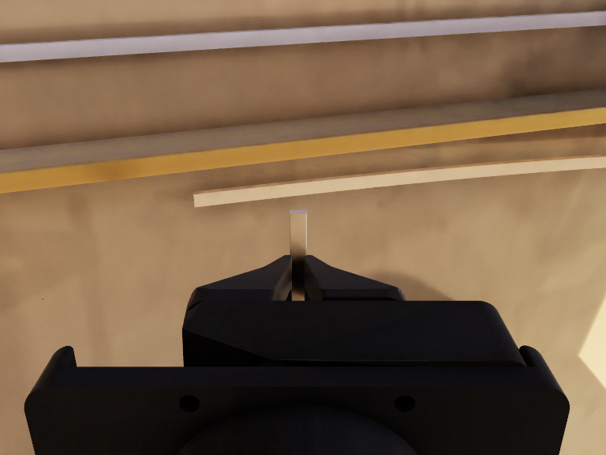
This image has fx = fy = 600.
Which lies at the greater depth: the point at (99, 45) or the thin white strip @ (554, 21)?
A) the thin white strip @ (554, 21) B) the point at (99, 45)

A)

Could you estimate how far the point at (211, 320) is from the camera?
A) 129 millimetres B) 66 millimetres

A)

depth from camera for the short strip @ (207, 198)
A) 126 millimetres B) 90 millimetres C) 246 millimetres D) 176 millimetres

C)

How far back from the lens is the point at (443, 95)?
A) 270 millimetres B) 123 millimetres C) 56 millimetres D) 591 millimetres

A)

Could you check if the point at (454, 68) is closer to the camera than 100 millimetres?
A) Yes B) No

B)

